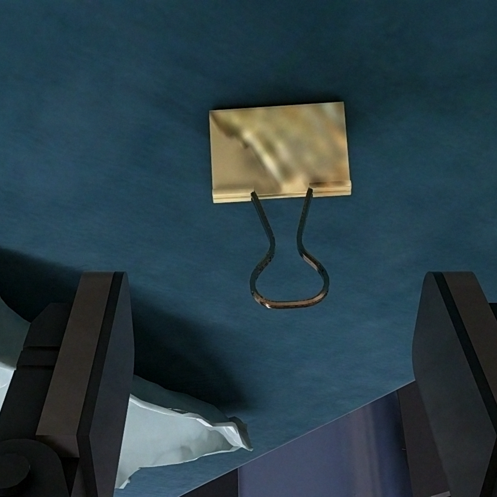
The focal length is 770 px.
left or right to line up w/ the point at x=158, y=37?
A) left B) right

A

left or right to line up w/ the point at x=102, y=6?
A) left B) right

A

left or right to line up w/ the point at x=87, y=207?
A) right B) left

B

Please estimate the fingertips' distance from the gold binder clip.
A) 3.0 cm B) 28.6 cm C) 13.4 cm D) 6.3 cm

D

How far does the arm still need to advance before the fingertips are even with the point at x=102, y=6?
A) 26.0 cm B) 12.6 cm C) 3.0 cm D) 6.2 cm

D

